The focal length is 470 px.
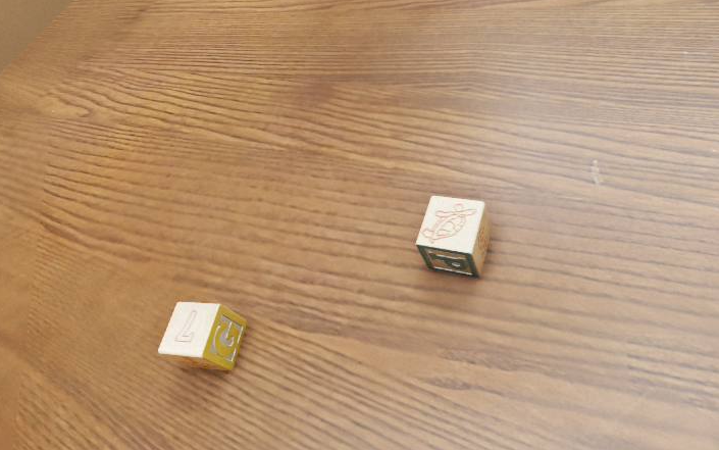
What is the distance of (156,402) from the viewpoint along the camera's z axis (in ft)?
0.934

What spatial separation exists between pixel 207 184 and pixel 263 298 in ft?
0.400

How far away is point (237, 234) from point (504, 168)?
0.603 ft

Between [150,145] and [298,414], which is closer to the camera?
[298,414]

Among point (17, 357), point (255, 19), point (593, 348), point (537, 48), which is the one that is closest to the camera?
point (593, 348)

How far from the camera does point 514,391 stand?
0.219m

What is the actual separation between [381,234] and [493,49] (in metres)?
0.165

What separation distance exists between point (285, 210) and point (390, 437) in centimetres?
16.0

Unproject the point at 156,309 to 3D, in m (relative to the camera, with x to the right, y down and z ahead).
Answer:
(-0.134, 0.055, 0.321)

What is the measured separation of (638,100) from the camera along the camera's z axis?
0.888ft

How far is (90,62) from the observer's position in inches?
21.92

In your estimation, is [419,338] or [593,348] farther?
[419,338]

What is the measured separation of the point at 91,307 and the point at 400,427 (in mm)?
241

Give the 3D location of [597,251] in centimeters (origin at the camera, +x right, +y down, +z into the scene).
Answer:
(12.1, 1.3, 23.7)

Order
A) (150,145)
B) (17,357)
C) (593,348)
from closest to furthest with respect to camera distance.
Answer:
(593,348) → (17,357) → (150,145)

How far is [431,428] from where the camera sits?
0.225m

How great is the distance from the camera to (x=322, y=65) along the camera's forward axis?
39.5 cm

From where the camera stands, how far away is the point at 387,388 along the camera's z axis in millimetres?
241

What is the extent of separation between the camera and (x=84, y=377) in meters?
0.313

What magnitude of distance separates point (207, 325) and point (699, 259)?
0.813 feet

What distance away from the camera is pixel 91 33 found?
23.73 inches

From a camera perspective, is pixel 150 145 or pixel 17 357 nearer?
pixel 17 357

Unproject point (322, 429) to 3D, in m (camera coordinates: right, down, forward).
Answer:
(-0.018, 0.101, 0.242)
